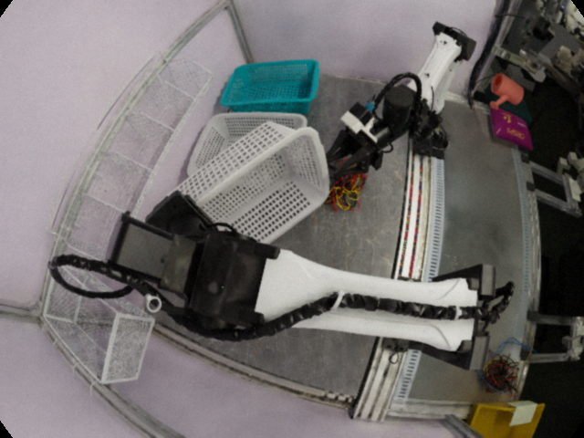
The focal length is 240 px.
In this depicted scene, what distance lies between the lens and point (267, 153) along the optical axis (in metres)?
0.35

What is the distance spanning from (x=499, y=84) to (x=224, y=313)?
1213mm

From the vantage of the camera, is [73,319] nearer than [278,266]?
No

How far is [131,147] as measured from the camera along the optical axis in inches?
21.87

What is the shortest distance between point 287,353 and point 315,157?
497 mm

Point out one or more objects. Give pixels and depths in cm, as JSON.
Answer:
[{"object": "toy watering can", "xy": [502, 84], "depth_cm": 62.8}, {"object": "teal plastic basket", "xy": [295, 90], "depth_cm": 90.5}, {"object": "white mesh hanging basket", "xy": [103, 380], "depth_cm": 25.2}, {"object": "white plastic basket", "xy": [305, 188], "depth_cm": 58.6}, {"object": "purple snack packet", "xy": [499, 118], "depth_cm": 66.0}]

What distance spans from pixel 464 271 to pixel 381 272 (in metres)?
0.46

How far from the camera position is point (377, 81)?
3.090 feet

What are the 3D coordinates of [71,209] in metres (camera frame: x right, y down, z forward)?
(-0.492, -0.021, 0.389)

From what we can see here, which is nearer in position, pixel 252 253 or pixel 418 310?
pixel 418 310

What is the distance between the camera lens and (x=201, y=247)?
0.728 feet

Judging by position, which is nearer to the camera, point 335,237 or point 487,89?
point 335,237

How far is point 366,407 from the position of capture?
0.50 metres

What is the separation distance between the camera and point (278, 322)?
6.12 inches

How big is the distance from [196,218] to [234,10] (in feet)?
3.09

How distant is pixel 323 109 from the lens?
0.85 meters

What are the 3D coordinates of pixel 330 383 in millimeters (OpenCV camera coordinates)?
(102, 434, 538)

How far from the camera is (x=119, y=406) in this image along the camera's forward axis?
0.748ft
